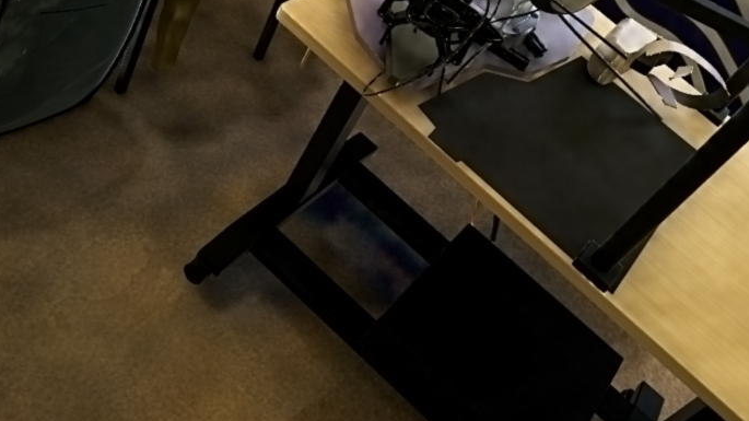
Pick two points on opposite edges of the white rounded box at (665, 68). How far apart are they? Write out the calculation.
True size ≈ 24.6 cm
Opposite edges: (609, 31), (722, 105)
Size in the image = sqrt((722 - 609)^2 + (105 - 31)^2) = 135 px
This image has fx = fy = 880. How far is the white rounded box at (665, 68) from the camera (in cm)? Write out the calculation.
Depth = focal length * true size / size in the image = 880 * 24.6 / 135 = 160.4 cm
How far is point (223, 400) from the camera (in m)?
1.689
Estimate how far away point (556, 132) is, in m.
1.433
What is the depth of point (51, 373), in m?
1.586
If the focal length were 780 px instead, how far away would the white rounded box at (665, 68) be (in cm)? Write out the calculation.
Depth = focal length * true size / size in the image = 780 * 24.6 / 135 = 142.1 cm
